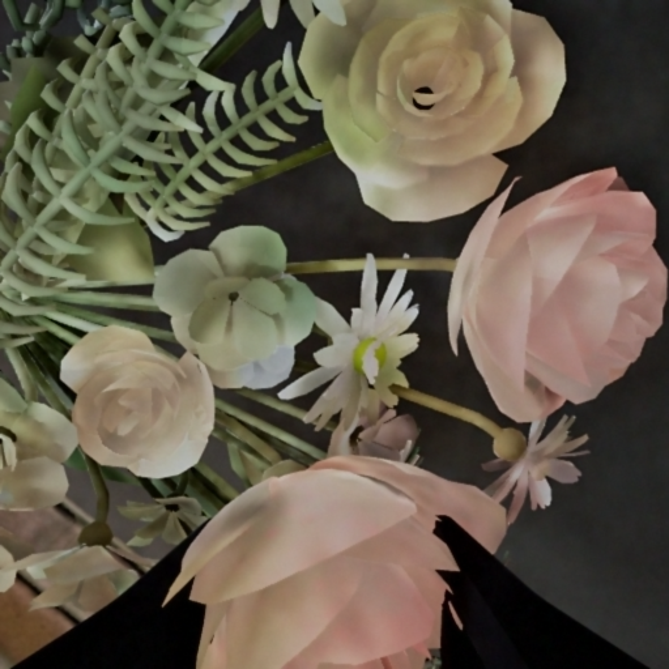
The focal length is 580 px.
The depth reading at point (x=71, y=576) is nine centimetres.
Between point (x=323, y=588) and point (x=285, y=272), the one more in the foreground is point (x=323, y=588).
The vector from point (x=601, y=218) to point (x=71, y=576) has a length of ten centimetres.
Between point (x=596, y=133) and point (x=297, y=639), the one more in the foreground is point (x=297, y=639).
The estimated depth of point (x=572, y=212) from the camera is nine centimetres.
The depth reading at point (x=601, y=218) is nine centimetres.
